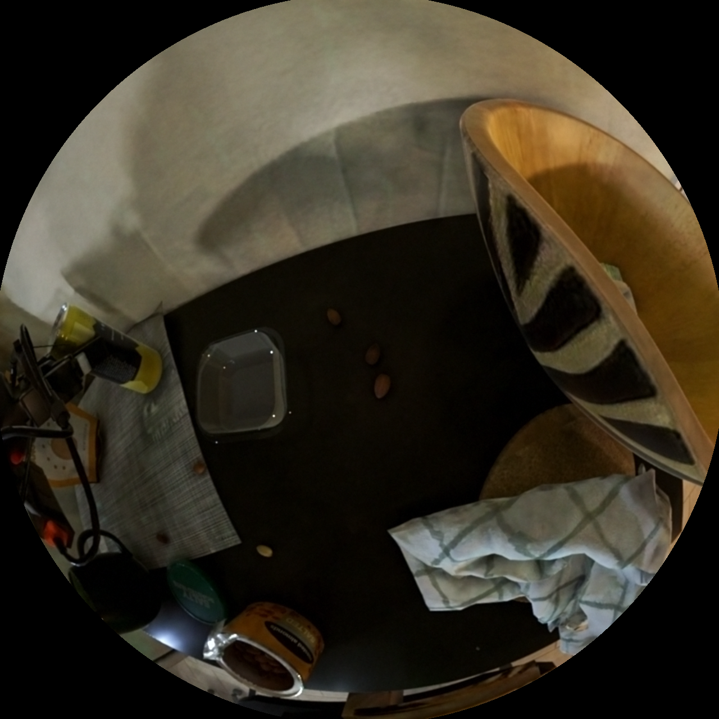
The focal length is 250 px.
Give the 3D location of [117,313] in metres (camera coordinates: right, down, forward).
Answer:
(-0.355, -0.068, 0.243)

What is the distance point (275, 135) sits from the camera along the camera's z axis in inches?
5.31

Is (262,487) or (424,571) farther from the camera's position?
(262,487)

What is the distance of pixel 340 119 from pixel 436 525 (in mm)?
292

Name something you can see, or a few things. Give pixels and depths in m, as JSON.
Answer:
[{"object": "open can", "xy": [271, 630], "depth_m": 0.105}, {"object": "green lid", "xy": [213, 605], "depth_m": 0.137}, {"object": "checked cloth", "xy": [561, 541], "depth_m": 0.068}, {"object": "clear small plastic container", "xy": [226, 369], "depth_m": 0.223}]

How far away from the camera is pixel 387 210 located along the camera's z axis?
0.236 m

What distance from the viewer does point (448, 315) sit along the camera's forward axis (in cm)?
21.1

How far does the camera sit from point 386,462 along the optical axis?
18.0 cm

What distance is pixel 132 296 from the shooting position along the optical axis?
0.233 m

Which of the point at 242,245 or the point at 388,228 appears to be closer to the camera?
the point at 242,245

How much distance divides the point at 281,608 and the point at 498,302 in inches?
13.61

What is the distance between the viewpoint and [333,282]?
242mm

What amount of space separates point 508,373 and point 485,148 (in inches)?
6.68

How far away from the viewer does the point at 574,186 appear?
143 mm

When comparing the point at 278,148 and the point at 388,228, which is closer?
the point at 278,148

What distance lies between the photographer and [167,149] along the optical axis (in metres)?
0.107

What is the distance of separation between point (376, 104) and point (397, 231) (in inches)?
5.69

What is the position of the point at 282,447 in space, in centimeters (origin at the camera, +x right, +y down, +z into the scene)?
(-6.4, 7.3, 19.5)
